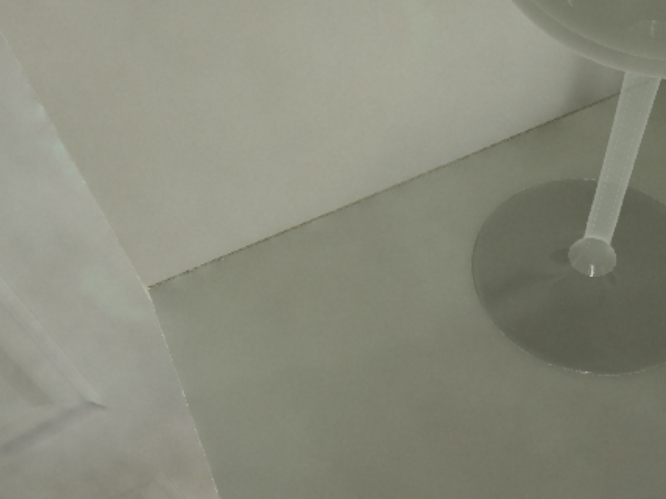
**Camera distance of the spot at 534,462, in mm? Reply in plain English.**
The depth of the spot at 534,462 is 243 mm.

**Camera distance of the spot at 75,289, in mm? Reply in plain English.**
The depth of the spot at 75,289 is 546 mm.

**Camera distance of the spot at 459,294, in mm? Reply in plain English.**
The depth of the spot at 459,294 is 276 mm.

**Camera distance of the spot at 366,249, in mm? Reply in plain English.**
The depth of the spot at 366,249 is 290 mm.

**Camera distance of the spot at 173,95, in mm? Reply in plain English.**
The depth of the spot at 173,95 is 227 mm.

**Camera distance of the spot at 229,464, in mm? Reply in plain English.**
The depth of the spot at 229,464 is 251 mm.

